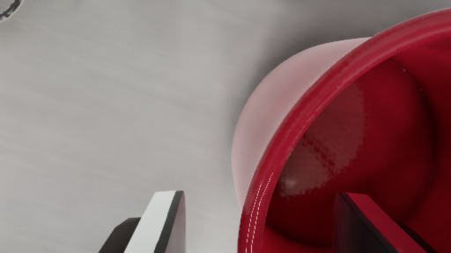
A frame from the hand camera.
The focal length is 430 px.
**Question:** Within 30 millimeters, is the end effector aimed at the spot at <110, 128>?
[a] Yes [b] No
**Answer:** [b]

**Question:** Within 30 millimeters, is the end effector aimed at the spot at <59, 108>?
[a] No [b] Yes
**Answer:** [a]

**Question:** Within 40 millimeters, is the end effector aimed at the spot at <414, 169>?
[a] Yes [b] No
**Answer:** [b]

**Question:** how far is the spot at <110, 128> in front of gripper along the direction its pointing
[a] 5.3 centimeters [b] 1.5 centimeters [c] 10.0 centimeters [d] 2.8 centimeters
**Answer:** [a]

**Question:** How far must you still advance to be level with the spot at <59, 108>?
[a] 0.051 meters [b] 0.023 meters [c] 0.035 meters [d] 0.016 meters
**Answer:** [a]

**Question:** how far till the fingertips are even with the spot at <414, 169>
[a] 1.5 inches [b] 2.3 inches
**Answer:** [b]

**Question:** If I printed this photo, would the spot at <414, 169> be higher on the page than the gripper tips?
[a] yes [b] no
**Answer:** [a]

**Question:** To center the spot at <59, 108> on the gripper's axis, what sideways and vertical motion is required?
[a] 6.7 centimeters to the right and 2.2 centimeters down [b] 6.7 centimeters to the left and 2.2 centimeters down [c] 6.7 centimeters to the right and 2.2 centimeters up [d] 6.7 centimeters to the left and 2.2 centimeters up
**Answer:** [d]

